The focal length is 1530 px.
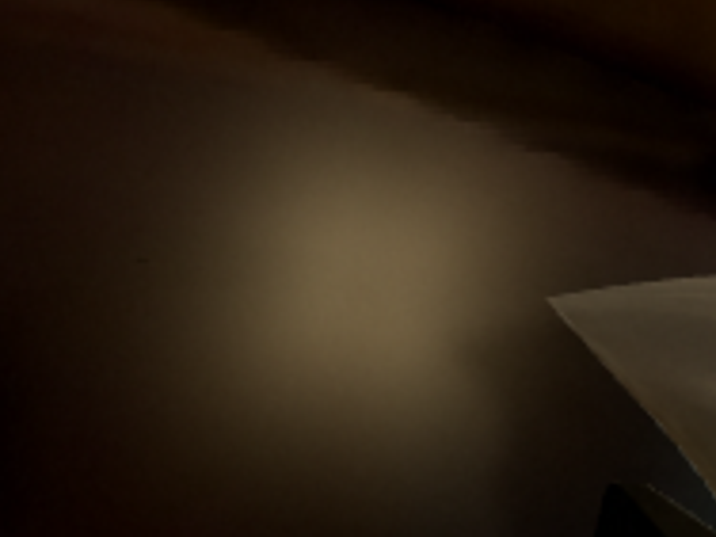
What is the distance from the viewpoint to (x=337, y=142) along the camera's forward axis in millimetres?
232

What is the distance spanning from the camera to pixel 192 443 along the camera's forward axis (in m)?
0.215

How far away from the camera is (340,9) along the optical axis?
0.238 m

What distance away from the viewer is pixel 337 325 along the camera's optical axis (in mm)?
225

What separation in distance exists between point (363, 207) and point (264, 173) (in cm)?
1.6

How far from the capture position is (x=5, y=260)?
0.216 meters

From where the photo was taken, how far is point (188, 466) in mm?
214

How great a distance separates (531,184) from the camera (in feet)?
0.778

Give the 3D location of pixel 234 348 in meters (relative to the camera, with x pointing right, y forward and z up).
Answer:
(-0.018, 0.220, -0.012)

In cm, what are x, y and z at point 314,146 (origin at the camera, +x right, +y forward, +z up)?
(-0.7, 23.1, 1.8)

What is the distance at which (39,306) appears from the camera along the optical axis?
0.707 feet

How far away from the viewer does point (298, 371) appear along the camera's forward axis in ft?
0.727

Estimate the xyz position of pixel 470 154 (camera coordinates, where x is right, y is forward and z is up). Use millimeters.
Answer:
(17, 236, 17)
